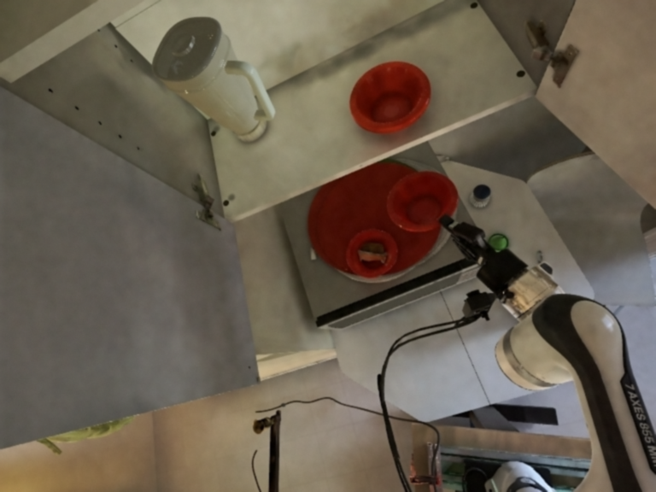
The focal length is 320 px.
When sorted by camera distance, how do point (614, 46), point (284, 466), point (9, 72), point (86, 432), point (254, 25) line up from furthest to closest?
1. point (284, 466)
2. point (254, 25)
3. point (86, 432)
4. point (614, 46)
5. point (9, 72)

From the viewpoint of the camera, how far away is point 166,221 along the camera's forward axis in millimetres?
500

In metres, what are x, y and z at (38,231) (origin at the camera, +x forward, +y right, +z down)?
(0.313, -0.285, -0.014)

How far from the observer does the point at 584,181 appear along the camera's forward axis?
1.20 m

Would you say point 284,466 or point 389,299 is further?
point 284,466

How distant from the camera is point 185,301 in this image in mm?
479

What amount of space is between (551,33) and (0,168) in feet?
2.38

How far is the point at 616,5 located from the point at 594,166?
3.215 ft

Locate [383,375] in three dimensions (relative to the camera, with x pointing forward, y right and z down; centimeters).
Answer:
(57.1, 9.9, 23.3)

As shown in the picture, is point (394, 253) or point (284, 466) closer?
point (394, 253)

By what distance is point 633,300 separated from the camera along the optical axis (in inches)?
47.69

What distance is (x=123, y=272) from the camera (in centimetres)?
39.1

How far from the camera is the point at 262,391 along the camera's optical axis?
2.02m

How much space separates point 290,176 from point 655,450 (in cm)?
65.7

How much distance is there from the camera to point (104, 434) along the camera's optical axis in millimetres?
570

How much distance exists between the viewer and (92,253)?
0.36 m

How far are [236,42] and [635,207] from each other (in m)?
1.54
